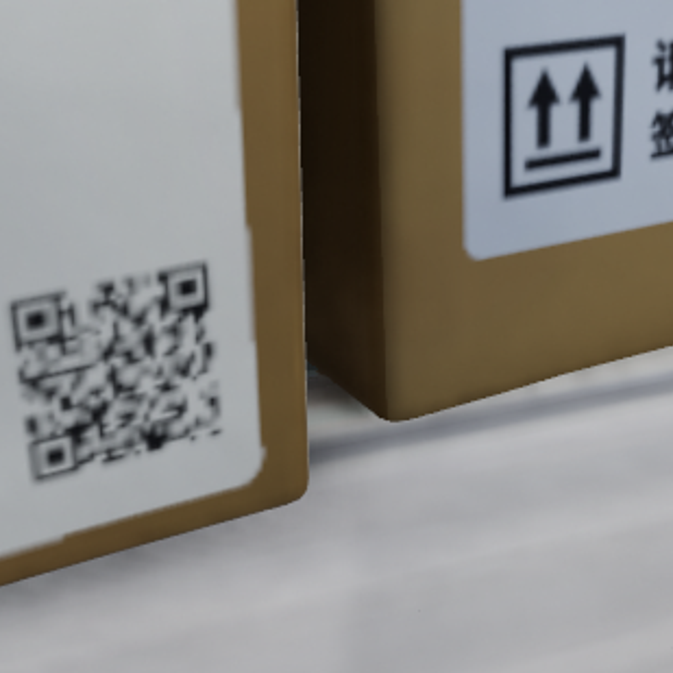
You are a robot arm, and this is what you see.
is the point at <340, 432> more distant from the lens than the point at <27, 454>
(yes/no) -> Yes
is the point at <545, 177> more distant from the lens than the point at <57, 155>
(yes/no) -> Yes
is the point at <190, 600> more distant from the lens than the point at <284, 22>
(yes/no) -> Yes
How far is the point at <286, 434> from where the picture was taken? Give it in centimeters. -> 10.1 centimeters
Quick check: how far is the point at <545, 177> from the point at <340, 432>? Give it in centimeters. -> 2.8 centimeters
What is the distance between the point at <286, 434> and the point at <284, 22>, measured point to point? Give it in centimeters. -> 3.0 centimeters
